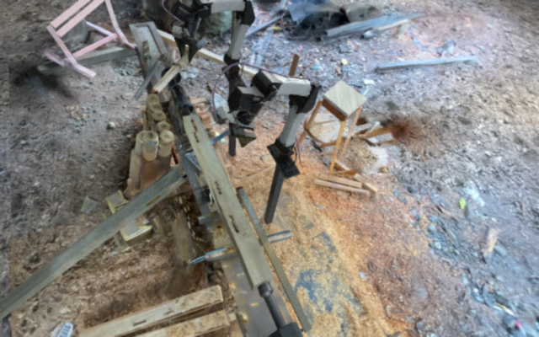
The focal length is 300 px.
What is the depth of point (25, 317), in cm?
164.1
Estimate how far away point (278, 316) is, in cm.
91.3
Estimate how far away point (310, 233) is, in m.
2.038
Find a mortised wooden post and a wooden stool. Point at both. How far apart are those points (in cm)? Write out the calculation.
Mortised wooden post: pixel (200, 140), depth: about 125.0 cm
Wooden stool: pixel (345, 96), depth: about 204.6 cm
Gap in the image plane: about 88.6 cm
Depth gap = 204.6 - 125.0 = 79.6 cm
Straight-line distance = sqrt(gap in the image plane^2 + depth gap^2) = sqrt(88.6^2 + 79.6^2) = 119.1 cm
